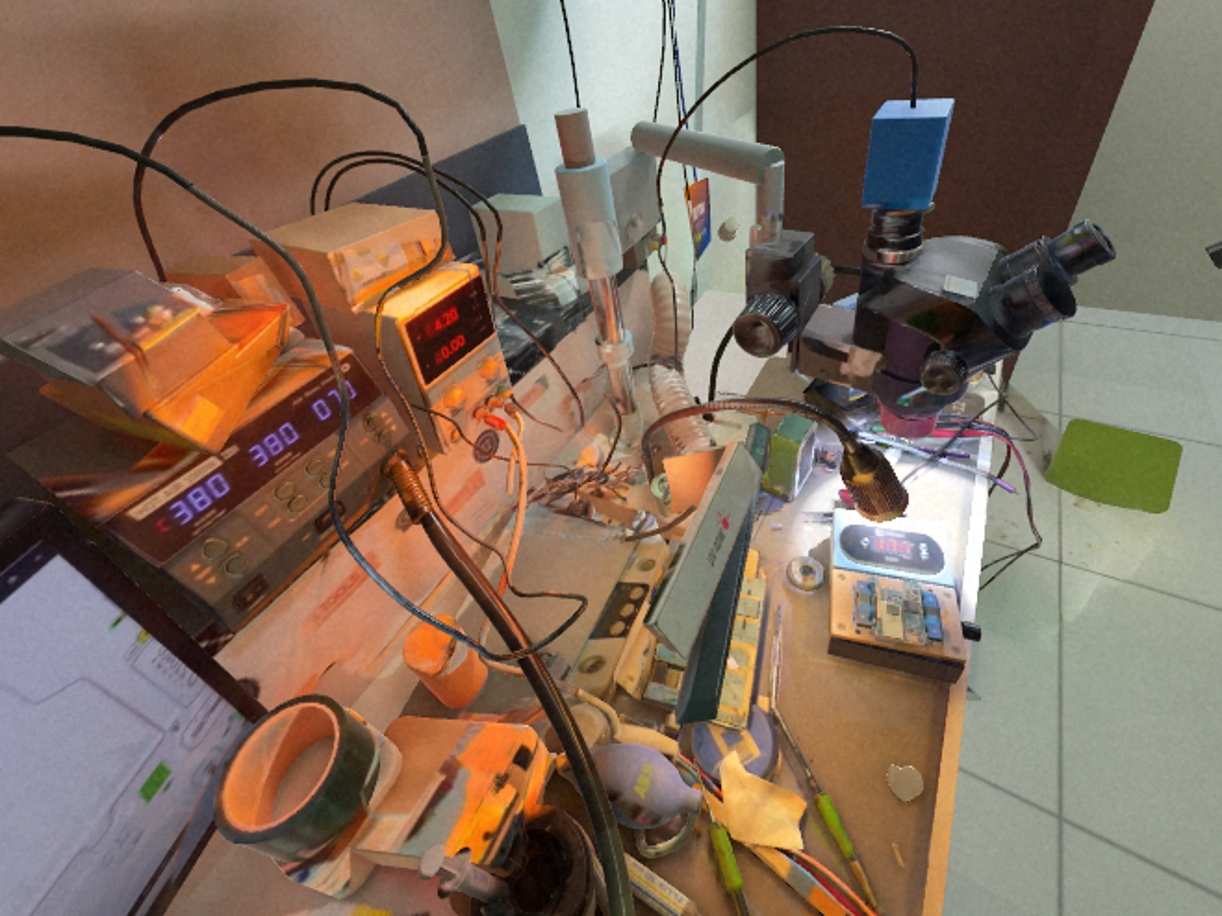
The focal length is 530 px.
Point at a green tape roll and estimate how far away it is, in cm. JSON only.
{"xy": [349, 794], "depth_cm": 41.6}
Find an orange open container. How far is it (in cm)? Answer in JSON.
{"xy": [191, 351], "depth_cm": 36.3}
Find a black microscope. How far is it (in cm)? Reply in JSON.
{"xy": [968, 321], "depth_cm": 39.4}
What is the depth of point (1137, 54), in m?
1.668
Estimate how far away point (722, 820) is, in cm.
44.3
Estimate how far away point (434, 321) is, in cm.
47.3
